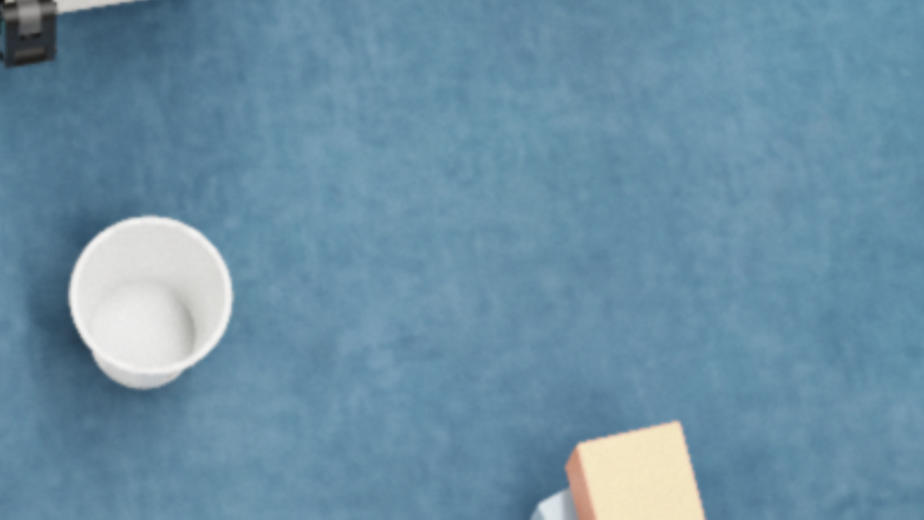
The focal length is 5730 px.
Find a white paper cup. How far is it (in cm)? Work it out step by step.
Location: (133, 317)
Opposite edges: (102, 232), (197, 361)
Size in pixels = √((197 − 102)² + (361 − 232)²) = 160 px
True size ≈ 7.5 cm
Depth = focal length × true size ÷ size in pixels = 5730 × 7.5 ÷ 160 = 268.6 cm
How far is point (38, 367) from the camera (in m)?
2.739
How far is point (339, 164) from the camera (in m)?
2.776
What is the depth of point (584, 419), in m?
2.749
